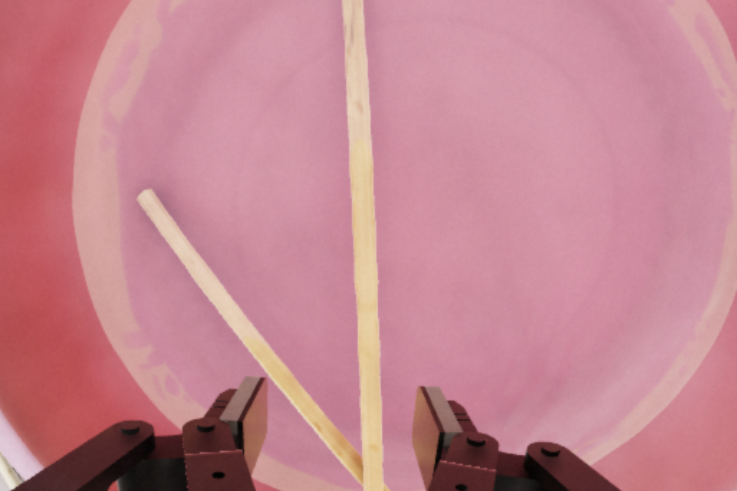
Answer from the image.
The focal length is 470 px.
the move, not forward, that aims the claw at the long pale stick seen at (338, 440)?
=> 0.3 cm left and 5.6 cm down, roughly.
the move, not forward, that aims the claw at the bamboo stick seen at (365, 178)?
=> 1.0 cm right and 7.9 cm up, roughly.
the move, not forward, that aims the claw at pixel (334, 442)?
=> 0.5 cm left and 5.7 cm down, roughly.
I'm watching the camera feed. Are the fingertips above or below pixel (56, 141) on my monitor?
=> The fingertips appear below pixel (56, 141) in the 2D image.
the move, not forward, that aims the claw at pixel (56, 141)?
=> 13.5 cm left and 10.4 cm up, roughly.
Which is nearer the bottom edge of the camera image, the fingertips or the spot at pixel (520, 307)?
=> The fingertips are nearer the bottom of the camera image than the spot at pixel (520, 307).
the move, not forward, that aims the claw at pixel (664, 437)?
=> 21.8 cm right and 7.6 cm down, roughly.
